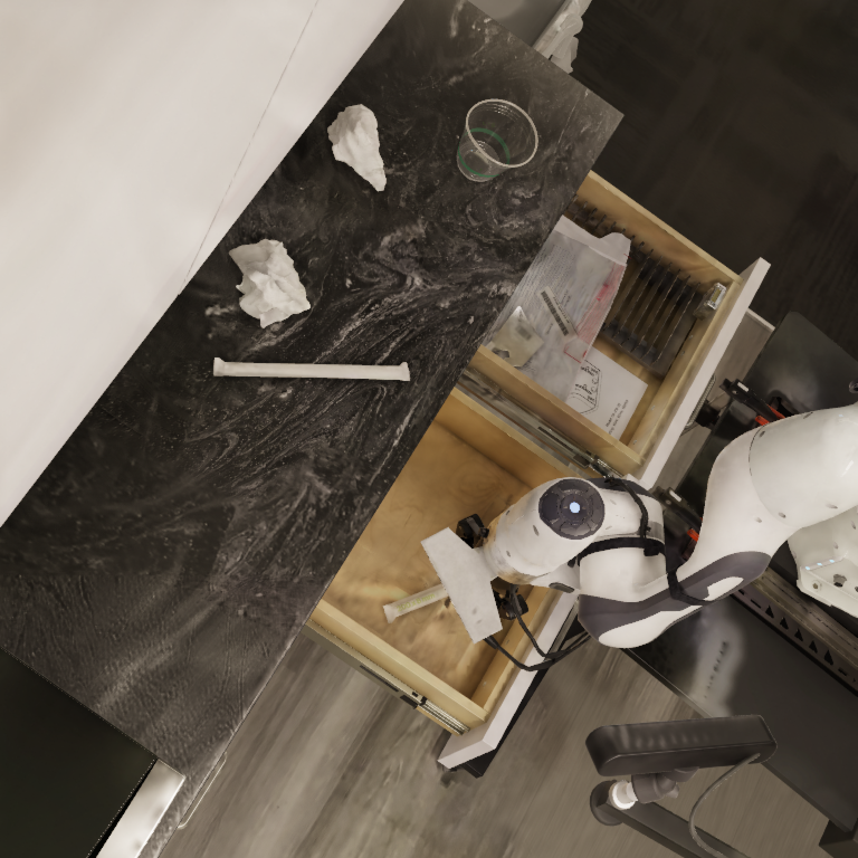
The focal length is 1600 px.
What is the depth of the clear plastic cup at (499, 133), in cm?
205.4
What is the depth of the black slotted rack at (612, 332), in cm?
239.0
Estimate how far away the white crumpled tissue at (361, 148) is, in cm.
201.7
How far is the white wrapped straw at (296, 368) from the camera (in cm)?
194.5
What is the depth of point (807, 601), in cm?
210.6
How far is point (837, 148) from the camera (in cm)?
346.0
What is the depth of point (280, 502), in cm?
182.4
